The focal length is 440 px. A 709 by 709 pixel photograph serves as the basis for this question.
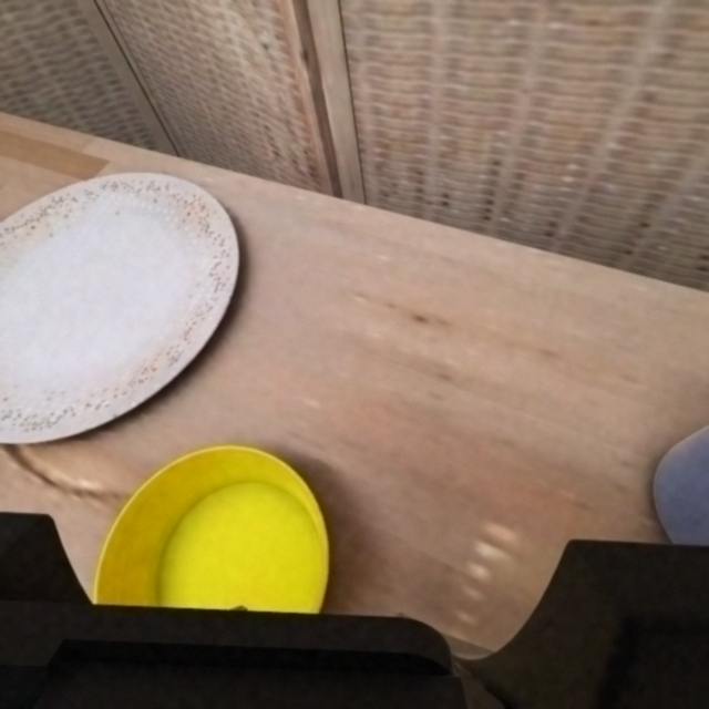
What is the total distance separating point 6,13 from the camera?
21.14 inches

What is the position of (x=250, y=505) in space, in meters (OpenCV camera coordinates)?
(-0.061, 0.089, 0.262)

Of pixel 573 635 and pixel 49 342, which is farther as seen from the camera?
pixel 49 342

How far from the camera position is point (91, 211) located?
15.77 inches

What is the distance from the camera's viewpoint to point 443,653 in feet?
0.11

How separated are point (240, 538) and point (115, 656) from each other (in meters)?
0.24

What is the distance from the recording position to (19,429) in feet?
0.96

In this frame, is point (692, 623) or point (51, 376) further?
point (51, 376)

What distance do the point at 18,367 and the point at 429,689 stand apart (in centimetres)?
39.7

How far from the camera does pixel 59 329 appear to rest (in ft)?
1.14

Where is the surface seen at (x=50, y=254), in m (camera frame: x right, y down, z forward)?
(-0.266, -0.088, 0.388)

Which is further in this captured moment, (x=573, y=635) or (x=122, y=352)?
(x=122, y=352)

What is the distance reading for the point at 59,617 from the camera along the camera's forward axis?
0.110 feet

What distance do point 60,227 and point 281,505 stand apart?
33.0cm

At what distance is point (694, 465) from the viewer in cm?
20.2

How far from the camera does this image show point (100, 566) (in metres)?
0.21

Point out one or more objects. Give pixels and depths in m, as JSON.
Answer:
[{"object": "white plate", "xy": [113, 261], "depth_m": 0.374}]

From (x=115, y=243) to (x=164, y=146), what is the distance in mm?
420
